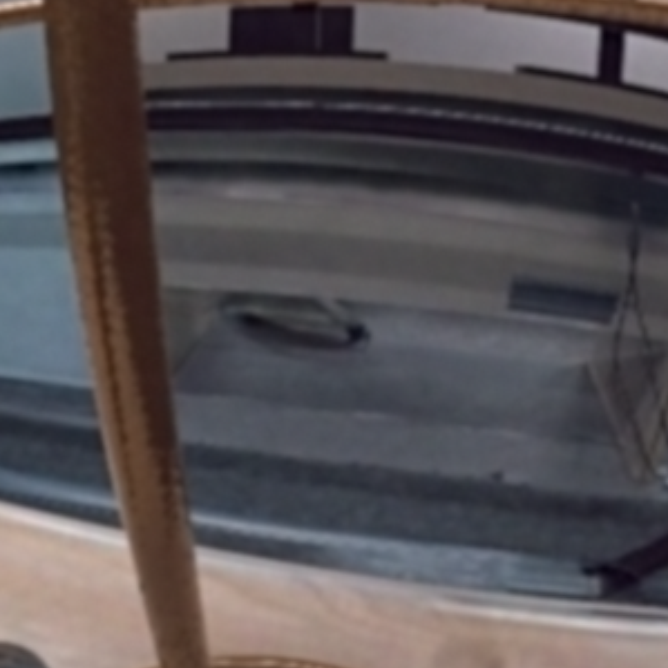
farther from camera (the point at x=132, y=141 vs the point at x=367, y=97): The point at x=367, y=97
the point at x=459, y=224 range from camera: 1119 mm
the point at x=461, y=300 or the point at x=21, y=586 farther away: The point at x=461, y=300
the point at x=338, y=65 depth: 1018 mm
the point at x=217, y=211 depth (from camera): 1174 mm
